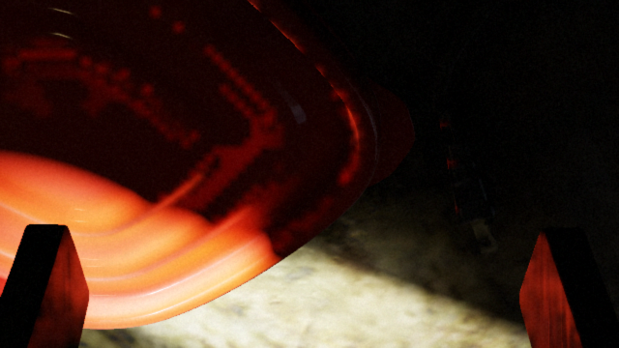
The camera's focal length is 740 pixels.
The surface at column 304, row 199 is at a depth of 23.9 centimetres.
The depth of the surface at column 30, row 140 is 21.3 centimetres.
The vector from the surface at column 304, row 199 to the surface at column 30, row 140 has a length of 8.4 centimetres.
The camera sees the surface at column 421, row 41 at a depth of 19.7 centimetres.
